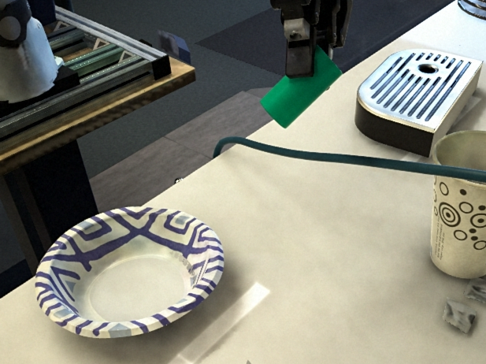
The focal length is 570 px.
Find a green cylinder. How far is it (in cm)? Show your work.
Pixel: (304, 91)
Edge pixels: (271, 116), (330, 59)
Size in pixels = √((330 − 271)² + (116 − 59)²) = 82 px
Actual size ≈ 6.1 cm
Distance = focal length × actual size / size in pixels = 570 × 6.1 / 82 = 42.4 cm
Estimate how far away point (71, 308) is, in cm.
47.2
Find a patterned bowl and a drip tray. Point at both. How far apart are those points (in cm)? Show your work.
Patterned bowl: pixel (153, 250), depth ≈ 54.6 cm
Drip tray: pixel (428, 102), depth ≈ 69.3 cm
Gap across the image ≈ 34.1 cm
Depth gap = 69.3 − 54.6 = 14.7 cm
Distance = √(gap across the image² + depth gap²) = √(34.1² + 14.7²) = 37.1 cm
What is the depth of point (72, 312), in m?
0.452
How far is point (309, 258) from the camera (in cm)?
54.5
